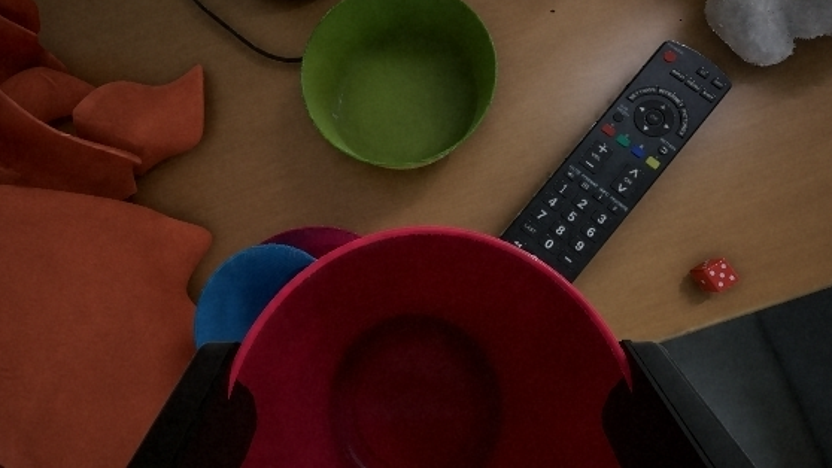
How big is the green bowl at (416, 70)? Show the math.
Actual size ≈ 12.0 cm
Edge pixels: (329, 142), (468, 4)
Size in the image = √((468 - 329)² + (142 - 4)²) = 196 px
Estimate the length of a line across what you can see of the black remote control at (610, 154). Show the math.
Actual size ≈ 4.9 cm
Edge pixels: (585, 134), (651, 187)
Size in the image = √((651 - 585)² + (187 - 134)²) = 85 px
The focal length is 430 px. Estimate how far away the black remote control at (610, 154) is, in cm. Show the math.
Depth = focal length × actual size / size in the image = 430 × 4.9 / 85 = 24.8 cm
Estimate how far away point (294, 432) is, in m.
0.107
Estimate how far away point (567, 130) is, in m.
0.292
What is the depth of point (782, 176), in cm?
27.6
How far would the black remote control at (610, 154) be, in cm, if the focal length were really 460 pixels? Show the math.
Depth = focal length × actual size / size in the image = 460 × 4.9 / 85 = 26.5 cm
